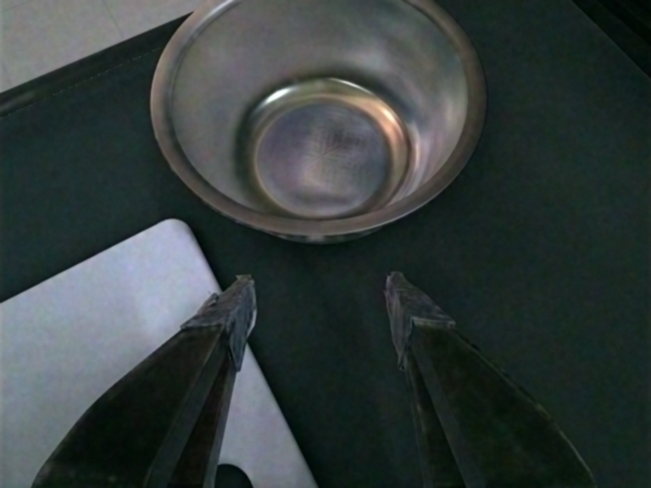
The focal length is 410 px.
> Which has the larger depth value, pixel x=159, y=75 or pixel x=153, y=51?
Pixel x=153, y=51
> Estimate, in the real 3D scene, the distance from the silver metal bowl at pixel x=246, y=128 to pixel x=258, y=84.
2.2 cm
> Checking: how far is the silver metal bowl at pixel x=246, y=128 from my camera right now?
19.9 cm
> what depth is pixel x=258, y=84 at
19.9 cm
